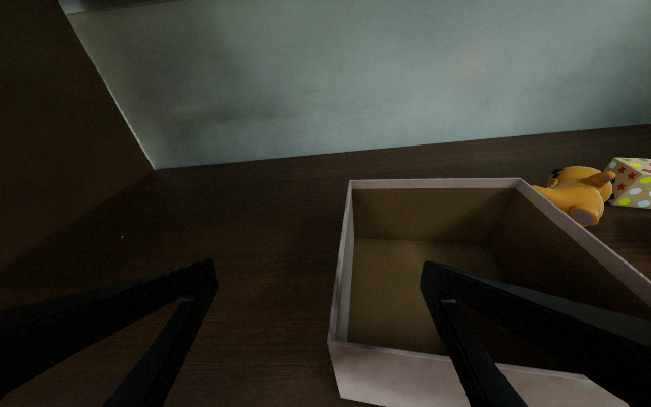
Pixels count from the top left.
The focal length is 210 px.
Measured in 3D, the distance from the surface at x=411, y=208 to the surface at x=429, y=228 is 1.7 in.
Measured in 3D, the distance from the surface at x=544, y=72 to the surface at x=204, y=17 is 31.2 in.
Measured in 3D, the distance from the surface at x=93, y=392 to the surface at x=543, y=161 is 31.0 in.
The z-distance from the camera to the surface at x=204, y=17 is 17.4 in.
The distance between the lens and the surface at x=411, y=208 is 10.5 in.
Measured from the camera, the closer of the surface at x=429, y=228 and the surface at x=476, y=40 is the surface at x=429, y=228.
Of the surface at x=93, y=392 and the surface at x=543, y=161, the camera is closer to the surface at x=93, y=392.
